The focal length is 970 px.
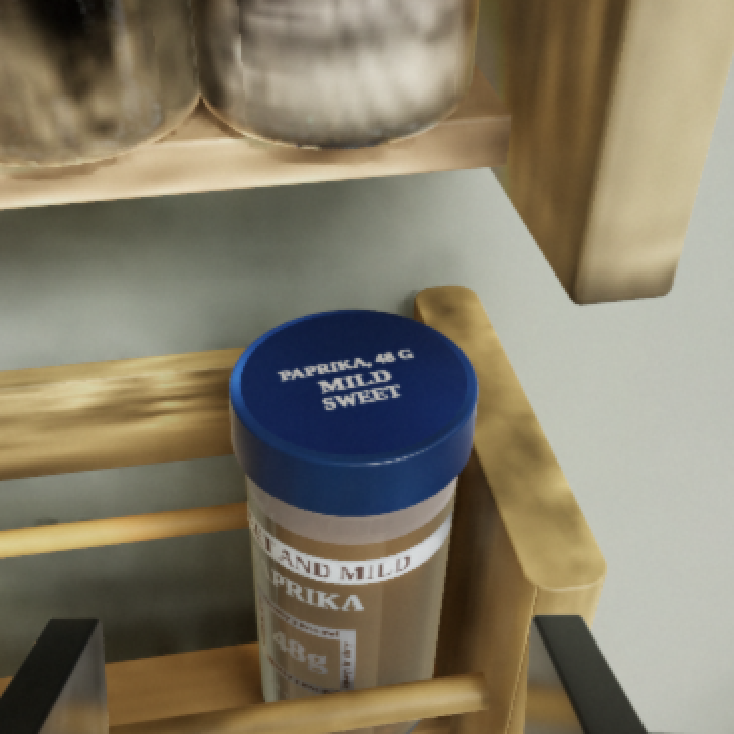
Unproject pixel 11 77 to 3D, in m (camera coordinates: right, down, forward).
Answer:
(-0.048, -0.039, 0.131)

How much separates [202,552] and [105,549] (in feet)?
0.09

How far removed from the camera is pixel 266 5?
0.435ft

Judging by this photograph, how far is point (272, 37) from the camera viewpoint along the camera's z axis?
0.14m

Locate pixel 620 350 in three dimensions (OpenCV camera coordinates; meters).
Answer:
(0.070, -0.004, 0.272)

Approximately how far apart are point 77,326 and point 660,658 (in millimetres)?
262

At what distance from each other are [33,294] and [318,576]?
0.320 ft

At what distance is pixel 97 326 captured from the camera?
236 mm

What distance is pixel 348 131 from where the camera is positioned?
0.14m

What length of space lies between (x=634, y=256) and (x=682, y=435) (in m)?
0.17

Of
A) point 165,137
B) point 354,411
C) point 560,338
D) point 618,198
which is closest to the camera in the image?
point 618,198

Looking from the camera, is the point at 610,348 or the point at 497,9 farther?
the point at 610,348

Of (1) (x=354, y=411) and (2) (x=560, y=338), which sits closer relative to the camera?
(1) (x=354, y=411)

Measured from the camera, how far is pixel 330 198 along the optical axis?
0.23 metres

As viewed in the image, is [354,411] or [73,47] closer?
[73,47]

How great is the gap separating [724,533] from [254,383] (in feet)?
0.70

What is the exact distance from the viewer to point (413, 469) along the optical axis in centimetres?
17.3

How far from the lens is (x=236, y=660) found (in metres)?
0.26

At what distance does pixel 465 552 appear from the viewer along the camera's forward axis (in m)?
0.21

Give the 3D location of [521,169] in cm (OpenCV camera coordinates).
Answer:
(2.4, -3.1, 15.6)

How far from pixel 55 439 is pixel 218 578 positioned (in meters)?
0.08

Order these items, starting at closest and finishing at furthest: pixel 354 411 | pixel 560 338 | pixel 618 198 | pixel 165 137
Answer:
1. pixel 618 198
2. pixel 165 137
3. pixel 354 411
4. pixel 560 338

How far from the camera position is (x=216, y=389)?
0.24m
